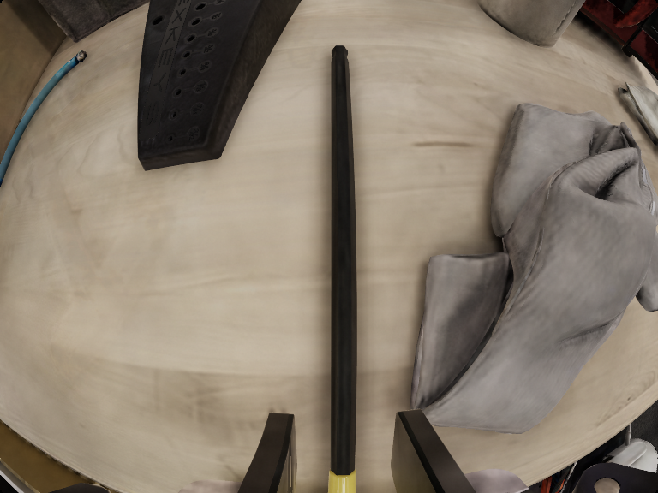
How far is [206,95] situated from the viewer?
0.453 feet

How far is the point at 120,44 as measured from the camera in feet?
0.62

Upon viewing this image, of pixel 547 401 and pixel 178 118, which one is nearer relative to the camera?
pixel 547 401

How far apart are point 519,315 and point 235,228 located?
5.41 inches

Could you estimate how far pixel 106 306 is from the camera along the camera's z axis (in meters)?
0.13

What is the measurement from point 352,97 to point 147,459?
0.26m

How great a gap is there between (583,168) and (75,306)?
31.1cm

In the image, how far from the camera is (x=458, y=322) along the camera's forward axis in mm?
117

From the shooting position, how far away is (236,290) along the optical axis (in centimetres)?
13.5

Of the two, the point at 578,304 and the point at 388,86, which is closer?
the point at 578,304

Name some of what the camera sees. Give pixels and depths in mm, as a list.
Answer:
- curved blue rod [83, 55]: 185 mm
- grey cloth [488, 332]: 120 mm

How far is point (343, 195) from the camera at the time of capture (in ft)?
0.43

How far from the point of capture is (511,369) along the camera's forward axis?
0.09 meters

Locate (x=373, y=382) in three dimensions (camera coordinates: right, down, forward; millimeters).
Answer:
(21, 66, 125)

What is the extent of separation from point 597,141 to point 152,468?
340 mm

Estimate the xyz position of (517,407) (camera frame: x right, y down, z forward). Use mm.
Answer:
(86, 73, 93)

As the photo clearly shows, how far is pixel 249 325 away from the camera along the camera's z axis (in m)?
0.13

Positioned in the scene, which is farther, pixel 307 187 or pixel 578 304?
pixel 307 187
